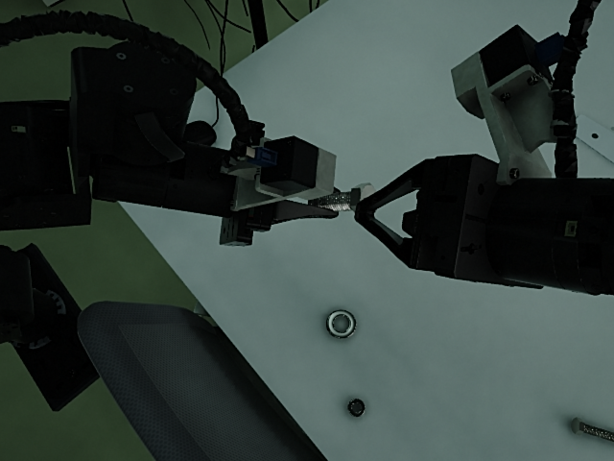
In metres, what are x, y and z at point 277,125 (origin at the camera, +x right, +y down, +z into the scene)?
(-0.045, -0.161, 0.686)

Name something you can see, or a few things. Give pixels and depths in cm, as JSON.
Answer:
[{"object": "small silver bolt", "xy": [579, 425], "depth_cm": 49.4}, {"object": "large silver washer", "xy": [340, 312], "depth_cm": 56.3}]

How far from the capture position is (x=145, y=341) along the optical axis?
0.47m

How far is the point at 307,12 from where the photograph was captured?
1785mm

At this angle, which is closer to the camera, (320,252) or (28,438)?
(320,252)

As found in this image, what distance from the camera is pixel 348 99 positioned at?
0.70 m

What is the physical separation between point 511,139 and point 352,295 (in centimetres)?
36.3

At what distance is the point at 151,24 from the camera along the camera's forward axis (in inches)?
70.44

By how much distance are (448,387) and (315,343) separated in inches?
6.54

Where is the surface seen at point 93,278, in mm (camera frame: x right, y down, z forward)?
(-659, 147, 1378)

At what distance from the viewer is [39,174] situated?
29.1 centimetres

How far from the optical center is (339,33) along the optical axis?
0.76 m

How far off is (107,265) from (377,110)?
1.05 metres

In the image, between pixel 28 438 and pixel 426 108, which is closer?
pixel 426 108

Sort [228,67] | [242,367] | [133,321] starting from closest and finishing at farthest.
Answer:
1. [133,321]
2. [242,367]
3. [228,67]

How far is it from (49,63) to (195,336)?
64.10 inches

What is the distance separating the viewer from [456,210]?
0.738 feet

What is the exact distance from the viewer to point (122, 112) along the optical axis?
0.27 m
